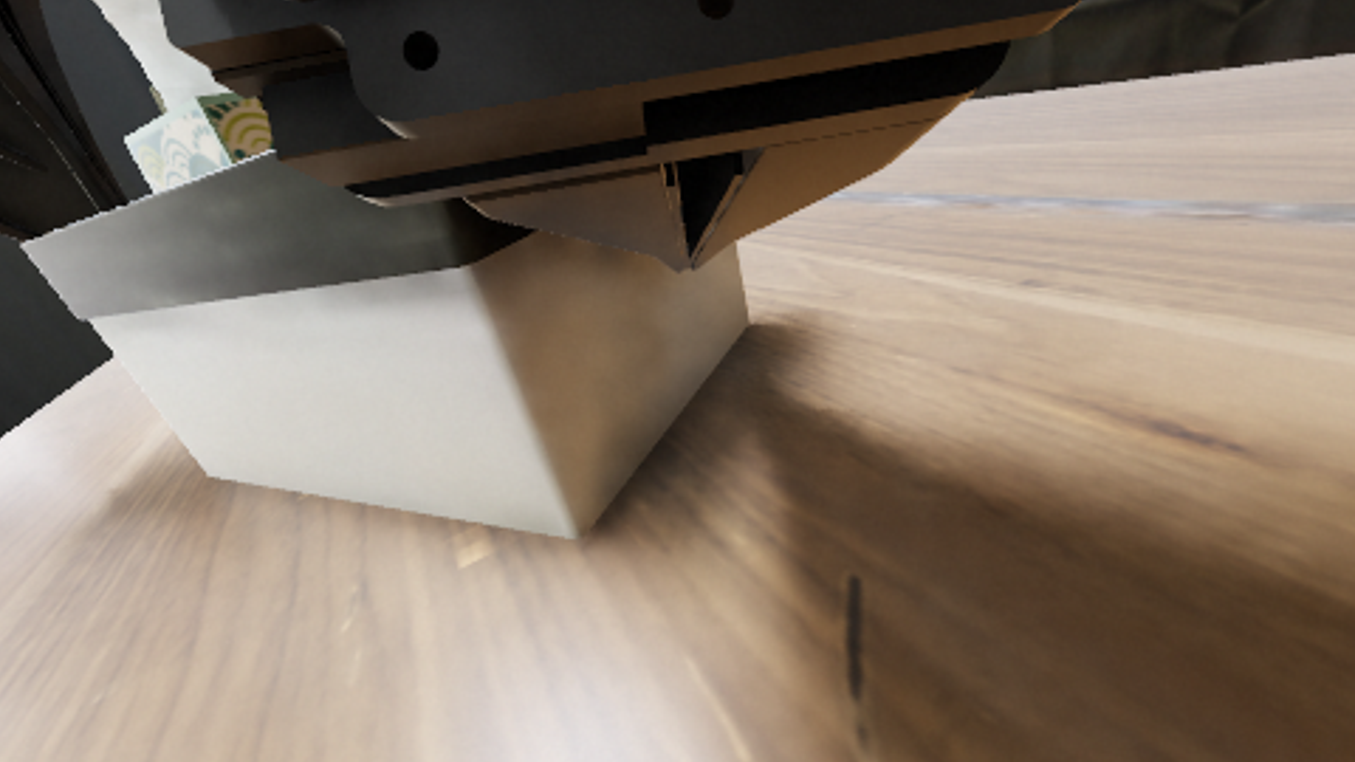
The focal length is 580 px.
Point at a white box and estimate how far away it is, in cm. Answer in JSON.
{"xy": [266, 379], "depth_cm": 14.1}
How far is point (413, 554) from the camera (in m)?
0.131
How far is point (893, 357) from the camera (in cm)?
15.4
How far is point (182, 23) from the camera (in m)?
0.039
